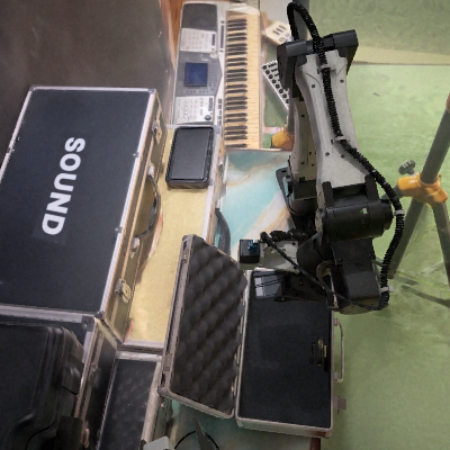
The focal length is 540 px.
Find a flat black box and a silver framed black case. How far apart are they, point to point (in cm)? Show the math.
Flat black box: pixel (201, 144), depth ≈ 109.5 cm
Silver framed black case: pixel (270, 390), depth ≈ 92.2 cm
Gap across the image ≈ 45.7 cm
Depth gap = 109.5 - 92.2 = 17.3 cm
Total distance = √(gap across the image² + depth gap²) = √(45.7² + 17.3²) = 48.9 cm
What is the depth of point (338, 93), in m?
0.687
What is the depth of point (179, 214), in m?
1.044
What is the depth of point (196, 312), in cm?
85.3
